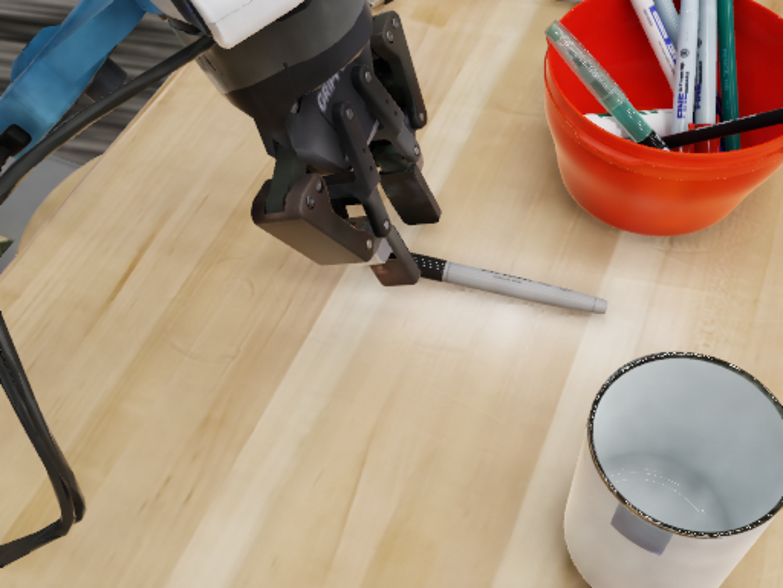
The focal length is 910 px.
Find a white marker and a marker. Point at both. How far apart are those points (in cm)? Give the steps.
White marker: pixel (704, 45), depth ≈ 49.5 cm
Marker: pixel (505, 280), depth ≈ 47.5 cm
Gap in the image plane ≈ 16.9 cm
Depth gap = 49.5 - 47.5 = 2.0 cm
Total distance = sqrt(gap in the image plane^2 + depth gap^2) = sqrt(16.9^2 + 2.0^2) = 17.0 cm
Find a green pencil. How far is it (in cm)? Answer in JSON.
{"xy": [730, 97], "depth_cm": 50.1}
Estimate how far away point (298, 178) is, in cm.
37.8
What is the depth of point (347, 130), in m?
0.393
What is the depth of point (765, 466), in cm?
34.7
